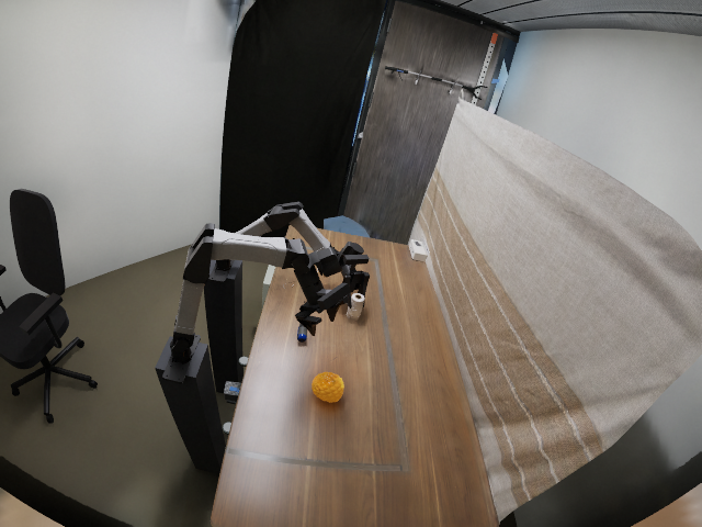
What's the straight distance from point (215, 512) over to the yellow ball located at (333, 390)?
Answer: 18.4 inches
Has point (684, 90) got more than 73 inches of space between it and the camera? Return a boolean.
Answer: False
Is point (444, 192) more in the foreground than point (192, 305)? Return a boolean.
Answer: False
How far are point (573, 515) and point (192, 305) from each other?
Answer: 70.6 inches
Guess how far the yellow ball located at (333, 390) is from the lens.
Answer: 35.5 inches
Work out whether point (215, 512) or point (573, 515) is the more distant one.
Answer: Point (573, 515)
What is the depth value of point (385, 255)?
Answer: 67.5 inches
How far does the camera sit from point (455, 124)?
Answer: 60.2 inches
